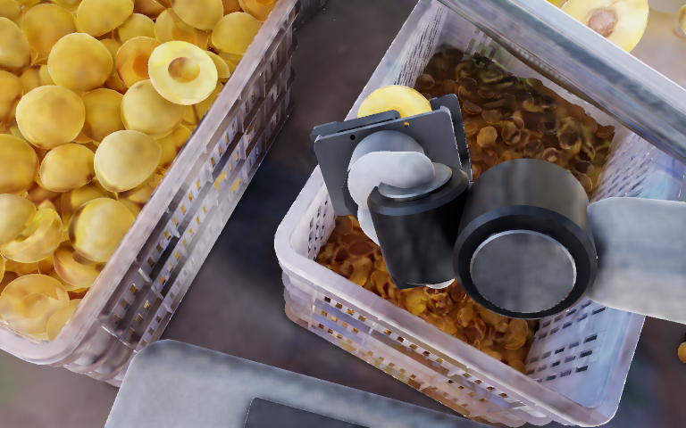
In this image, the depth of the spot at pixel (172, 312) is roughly 76.2 cm.
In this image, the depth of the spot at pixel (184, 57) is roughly 59.1 cm.
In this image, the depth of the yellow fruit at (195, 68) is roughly 59.8 cm.
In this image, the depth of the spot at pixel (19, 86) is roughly 60.9 cm.
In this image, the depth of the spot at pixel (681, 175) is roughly 61.3 cm.
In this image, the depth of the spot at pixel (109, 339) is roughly 60.0 cm.
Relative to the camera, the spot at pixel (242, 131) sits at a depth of 71.3 cm.
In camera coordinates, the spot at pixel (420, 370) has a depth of 68.8 cm.
